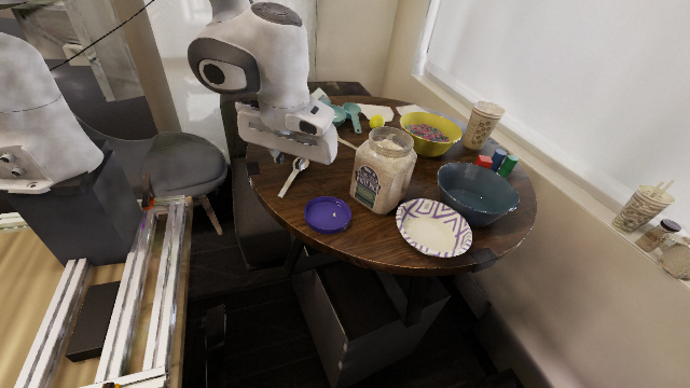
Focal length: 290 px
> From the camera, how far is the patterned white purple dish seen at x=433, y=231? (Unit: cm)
around 59.9 cm
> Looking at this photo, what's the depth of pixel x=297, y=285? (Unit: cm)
around 141.5 cm
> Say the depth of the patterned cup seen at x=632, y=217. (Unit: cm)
around 90.8 cm
